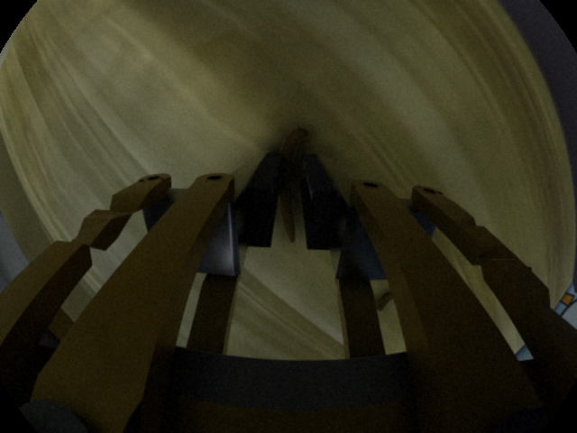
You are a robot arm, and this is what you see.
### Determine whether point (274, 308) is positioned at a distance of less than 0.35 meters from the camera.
Yes

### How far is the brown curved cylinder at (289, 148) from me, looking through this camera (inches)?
4.8 inches

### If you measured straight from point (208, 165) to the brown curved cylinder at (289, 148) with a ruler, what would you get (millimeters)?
53 millimeters

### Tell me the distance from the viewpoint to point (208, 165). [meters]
0.137 meters

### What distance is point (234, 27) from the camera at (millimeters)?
110 millimeters

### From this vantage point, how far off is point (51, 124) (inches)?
4.8 inches

